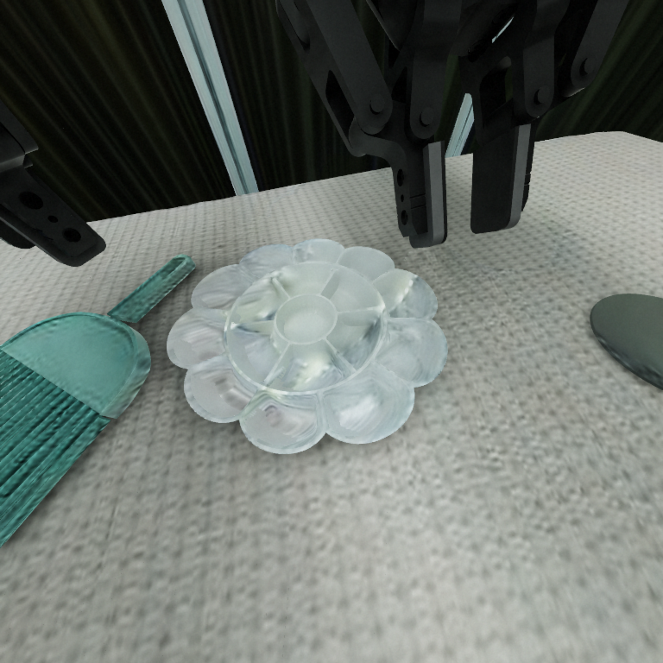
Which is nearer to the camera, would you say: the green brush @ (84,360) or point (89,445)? Going with point (89,445).
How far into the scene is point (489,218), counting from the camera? Estimated at 10.4 cm.
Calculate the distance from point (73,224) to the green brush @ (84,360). They're about 8.9 cm apart.
